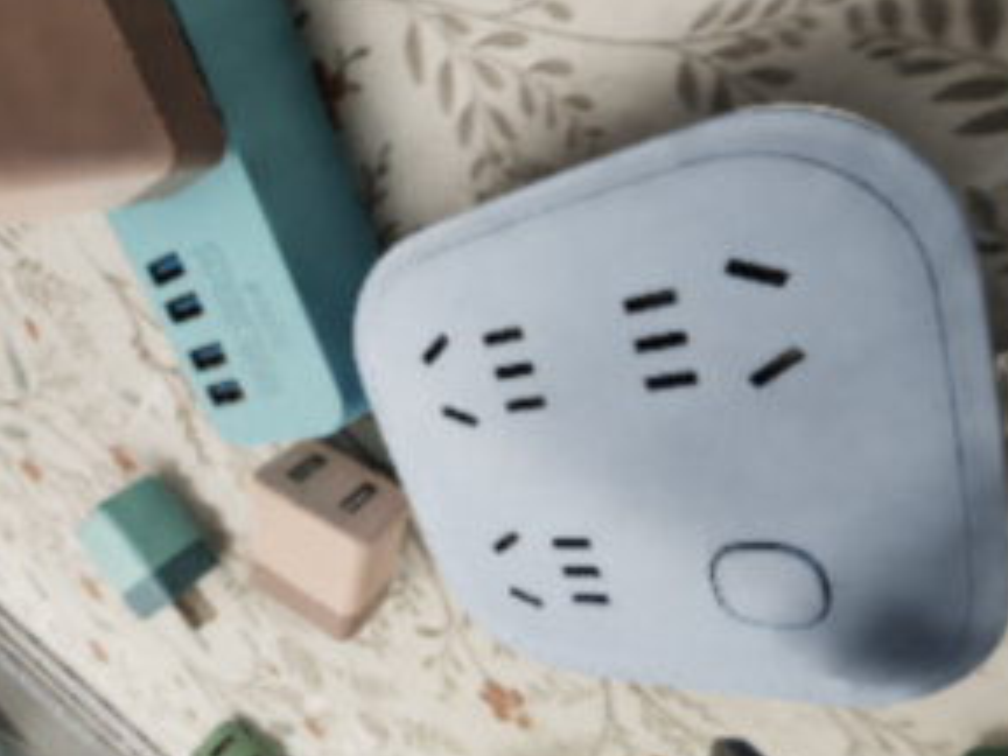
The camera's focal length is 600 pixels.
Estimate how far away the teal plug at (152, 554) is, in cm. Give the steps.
Actual size ≈ 6.2 cm
Endpoints: (106, 497), (206, 622)
Apparent size = √((206 - 106)² + (622 - 497)²) = 160 px
Depth = focal length · actual size / apparent size = 600 · 6.2 / 160 = 23.2 cm
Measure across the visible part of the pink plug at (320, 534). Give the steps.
Actual size ≈ 5.0 cm
Endpoints: (281, 605), (359, 465)
Apparent size = √((359 - 281)² + (605 - 465)²) = 160 px
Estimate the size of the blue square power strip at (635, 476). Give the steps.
Actual size ≈ 9.9 cm
Endpoints: (434, 558), (989, 335)
Apparent size = √((989 - 434)² + (558 - 335)²) = 598 px
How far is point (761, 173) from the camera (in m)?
0.075
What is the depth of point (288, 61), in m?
0.127
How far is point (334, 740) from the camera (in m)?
0.264
